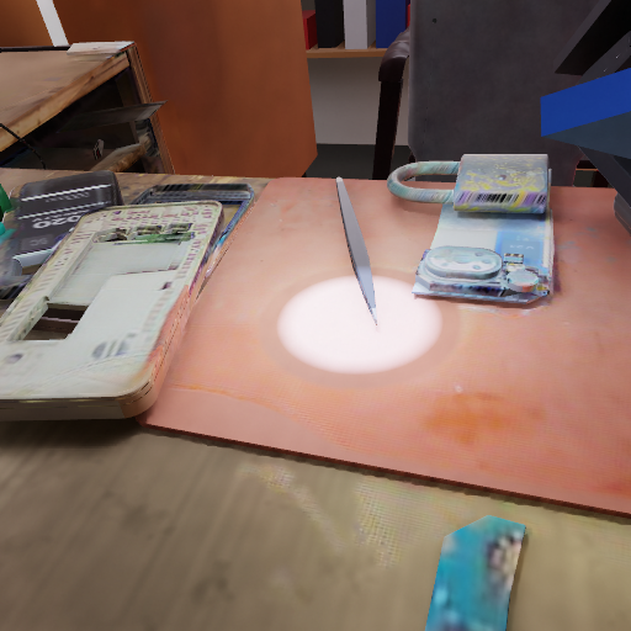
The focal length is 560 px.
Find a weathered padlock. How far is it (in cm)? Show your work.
Position in the image: (483, 187)
Edge pixels: (386, 183), (548, 183)
Apparent span = 548 - 386 = 162 px
True span ≈ 7.4 cm
Depth = focal length × true span / apparent span = 560 × 7.4 / 162 = 25.6 cm
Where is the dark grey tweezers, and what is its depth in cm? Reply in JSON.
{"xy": [362, 261], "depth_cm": 23.5}
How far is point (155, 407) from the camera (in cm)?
18.2
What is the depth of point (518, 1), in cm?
50.1
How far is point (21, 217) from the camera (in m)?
0.301
